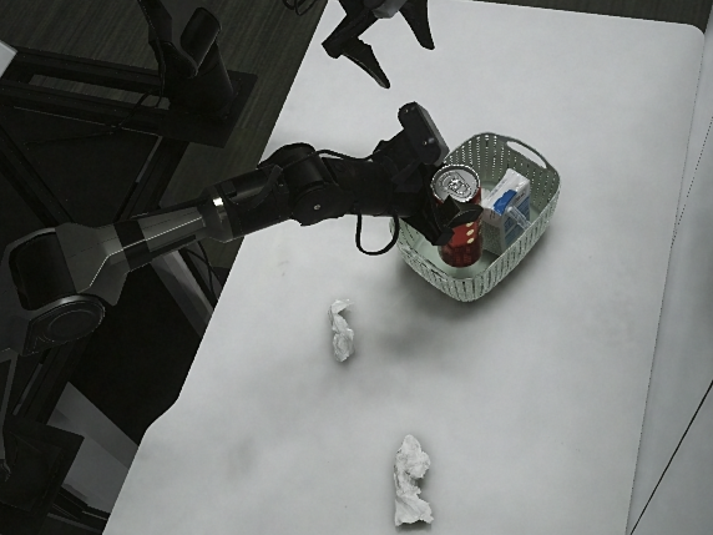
estimated 3D distance, the white crumpled tissue at x=413, y=457 to the spot at pixel x=231, y=50: 1.728 metres
the spot at pixel x=249, y=281–the spot at pixel x=586, y=374 distance: 0.467 metres
the white crumpled tissue at x=413, y=457 depth value: 1.049 metres
distance camera to the spot at pixel x=81, y=50: 2.591 metres
